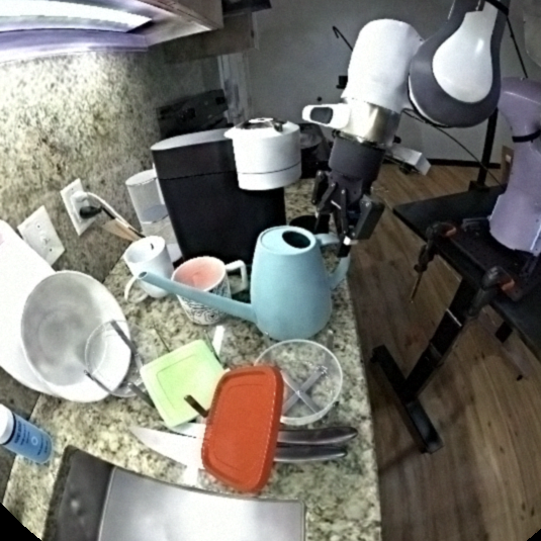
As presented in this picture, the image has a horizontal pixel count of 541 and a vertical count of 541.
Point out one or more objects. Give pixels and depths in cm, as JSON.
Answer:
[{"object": "red food box lid", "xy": [251, 437], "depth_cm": 25.2}, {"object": "light blue watering can", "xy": [289, 270], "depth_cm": 36.9}]

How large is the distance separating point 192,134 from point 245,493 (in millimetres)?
615

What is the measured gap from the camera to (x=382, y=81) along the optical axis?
0.25m

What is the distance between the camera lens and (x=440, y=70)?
0.518ft

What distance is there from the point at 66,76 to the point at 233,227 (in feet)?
1.81

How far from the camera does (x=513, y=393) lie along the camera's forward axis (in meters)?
0.91

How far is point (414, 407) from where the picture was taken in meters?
0.98

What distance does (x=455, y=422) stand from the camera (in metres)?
0.93

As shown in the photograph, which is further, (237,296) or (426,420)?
(426,420)

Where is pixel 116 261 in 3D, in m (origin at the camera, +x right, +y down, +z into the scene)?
(-0.451, -0.014, 0.704)

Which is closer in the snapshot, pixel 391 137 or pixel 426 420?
pixel 391 137

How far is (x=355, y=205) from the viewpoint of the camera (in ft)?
1.17

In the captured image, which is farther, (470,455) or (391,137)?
(470,455)

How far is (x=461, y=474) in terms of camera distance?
733 mm

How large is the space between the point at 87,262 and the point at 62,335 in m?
0.23

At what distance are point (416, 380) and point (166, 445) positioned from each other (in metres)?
0.93

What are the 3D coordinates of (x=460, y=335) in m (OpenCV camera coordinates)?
(0.432, 0.165, 0.503)

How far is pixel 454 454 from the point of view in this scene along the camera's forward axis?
817mm
